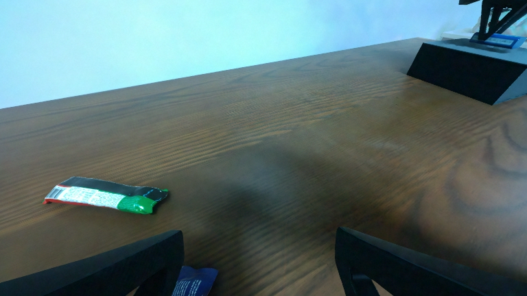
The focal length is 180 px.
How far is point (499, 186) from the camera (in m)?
0.23
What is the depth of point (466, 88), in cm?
41.9
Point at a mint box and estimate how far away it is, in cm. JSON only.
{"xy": [510, 43], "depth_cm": 38.3}
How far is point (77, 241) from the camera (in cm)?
17.3
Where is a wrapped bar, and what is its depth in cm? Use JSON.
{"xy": [90, 192], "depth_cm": 19.3}
